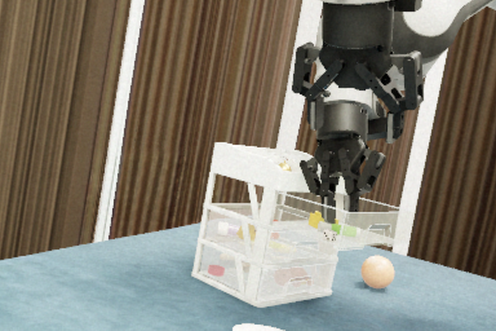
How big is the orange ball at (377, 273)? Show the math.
Actual size ≈ 6.1 cm
Opposite edges: (377, 256), (377, 288)
Apparent size = 288 - 256 = 32 px
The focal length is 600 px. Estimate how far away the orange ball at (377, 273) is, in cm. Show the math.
Distance from the camera = focal length * actual size / apparent size = 600 * 6.1 / 32 = 114.4 cm
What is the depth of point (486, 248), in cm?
184.1
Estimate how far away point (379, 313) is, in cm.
101.5
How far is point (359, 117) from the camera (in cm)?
88.9
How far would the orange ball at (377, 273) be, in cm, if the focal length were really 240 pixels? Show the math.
Distance from the camera = focal length * actual size / apparent size = 240 * 6.1 / 32 = 45.8 cm
